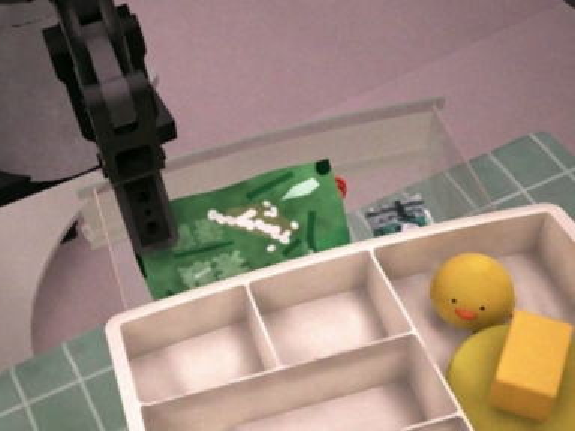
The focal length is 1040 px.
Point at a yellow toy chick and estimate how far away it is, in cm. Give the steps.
Pixel: (460, 298)
Edge pixels: (434, 304), (510, 279)
Size in pixels = sqrt((510 - 434)**2 + (304 - 279)**2) = 80 px
Real size ~ 3.5 cm
Distance from the camera = focal length * real size / size in pixels = 1040 * 3.5 / 80 = 45.5 cm
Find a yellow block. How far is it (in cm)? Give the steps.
Pixel: (533, 377)
Edge pixels: (517, 414), (545, 317)
Size in pixels = sqrt((545 - 517)**2 + (414 - 317)**2) = 101 px
Real size ~ 4.1 cm
Distance from the camera = focal length * real size / size in pixels = 1040 * 4.1 / 101 = 42.2 cm
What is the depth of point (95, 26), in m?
0.406
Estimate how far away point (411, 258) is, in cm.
47.7
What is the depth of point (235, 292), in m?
0.461
